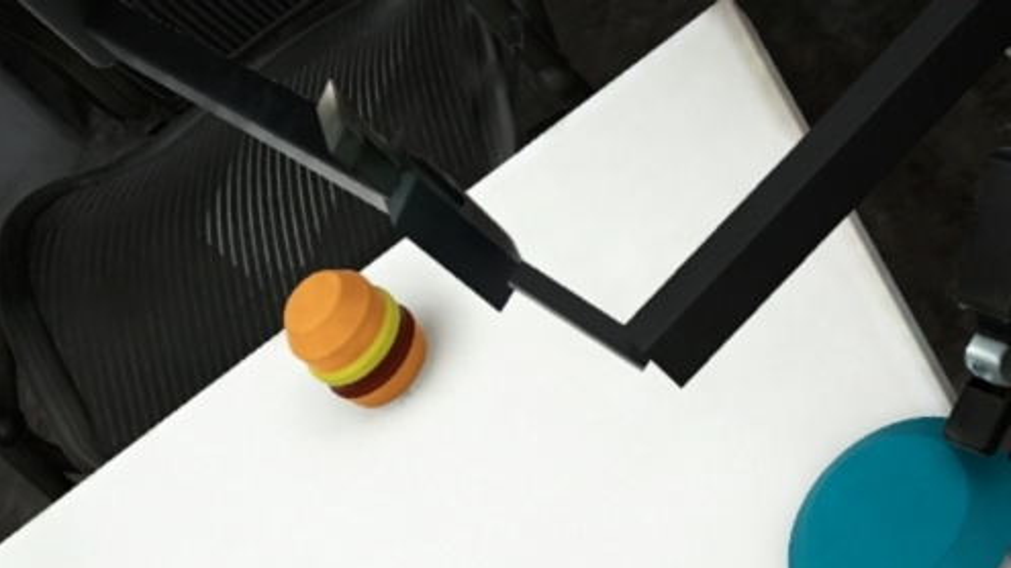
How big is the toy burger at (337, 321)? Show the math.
True size: about 7.1 cm
Edges: (298, 286), (409, 386)
Size in the image = sqrt((409 - 298)^2 + (386 - 286)^2) = 149 px
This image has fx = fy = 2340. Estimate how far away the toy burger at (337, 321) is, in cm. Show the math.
Depth = focal length * true size / size in the image = 2340 * 7.1 / 149 = 111.5 cm
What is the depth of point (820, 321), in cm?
97.0
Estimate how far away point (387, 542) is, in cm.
107.1
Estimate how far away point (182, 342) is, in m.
1.906
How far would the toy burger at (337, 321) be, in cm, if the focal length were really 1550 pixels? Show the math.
Depth = focal length * true size / size in the image = 1550 * 7.1 / 149 = 73.9 cm
